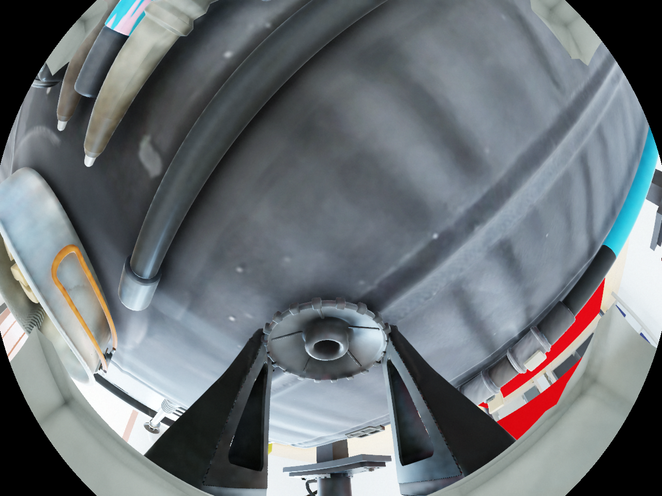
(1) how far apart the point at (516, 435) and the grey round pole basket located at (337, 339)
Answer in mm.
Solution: 837
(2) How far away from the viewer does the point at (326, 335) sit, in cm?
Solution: 8.6
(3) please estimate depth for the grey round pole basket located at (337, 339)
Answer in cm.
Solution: 8.7
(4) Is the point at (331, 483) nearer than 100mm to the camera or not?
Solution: no
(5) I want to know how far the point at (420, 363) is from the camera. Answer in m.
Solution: 0.069
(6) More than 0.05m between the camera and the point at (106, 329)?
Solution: yes
